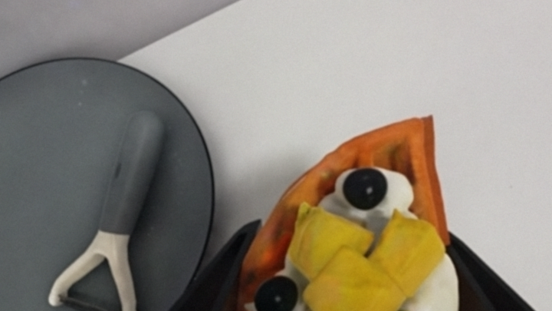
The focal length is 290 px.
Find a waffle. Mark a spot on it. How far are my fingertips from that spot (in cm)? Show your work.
Where the fingertips would meet: at (344, 249), depth: about 11.8 cm
Waffle: at (334, 242), depth: about 7.2 cm
Ahead = object depth - fingertip depth = 7.2 - 11.8 = -4.6 cm
Right of the fingertips: about -0.7 cm
Down from the fingertips: about -0.9 cm
Straight-line distance = sqrt(ahead^2 + right^2 + down^2) = sqrt((-4.6)^2 + (-0.7)^2 + (-0.9)^2) = 4.7 cm
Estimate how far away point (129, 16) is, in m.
0.220
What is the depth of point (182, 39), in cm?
24.4
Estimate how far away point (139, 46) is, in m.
0.246
